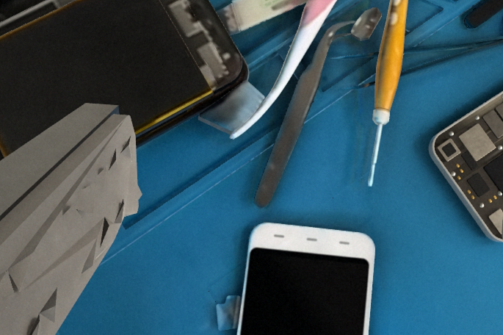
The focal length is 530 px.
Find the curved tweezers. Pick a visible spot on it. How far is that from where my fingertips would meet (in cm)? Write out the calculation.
Where the fingertips would meet: at (323, 176), depth: about 7.3 cm
Curved tweezers: at (266, 189), depth: about 24.7 cm
Ahead = object depth - fingertip depth = 24.7 - 7.3 = 17.4 cm
Right of the fingertips: about -2.7 cm
Down from the fingertips: about 2.3 cm
Distance = sqrt(ahead^2 + right^2 + down^2) = sqrt(17.4^2 + (-2.7)^2 + 2.3^2) = 17.8 cm
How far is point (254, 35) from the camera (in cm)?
27.0
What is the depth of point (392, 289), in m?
0.25
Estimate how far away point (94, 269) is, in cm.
6.3
